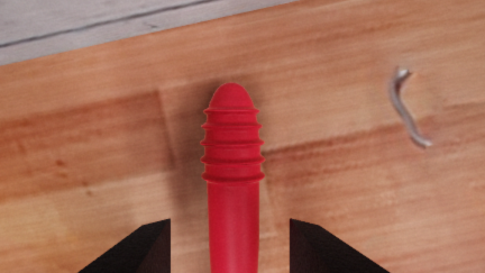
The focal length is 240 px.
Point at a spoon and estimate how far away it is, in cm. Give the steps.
Location: (228, 214)
Edge pixels: (207, 202), (259, 202)
Size in pixels = 259 - 207 = 52 px
Real size ~ 1.6 cm
Depth = focal length * real size / size in pixels = 240 * 1.6 / 52 = 7.4 cm
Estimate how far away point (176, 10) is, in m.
0.079
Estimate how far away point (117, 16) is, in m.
0.075
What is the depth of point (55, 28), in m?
0.074
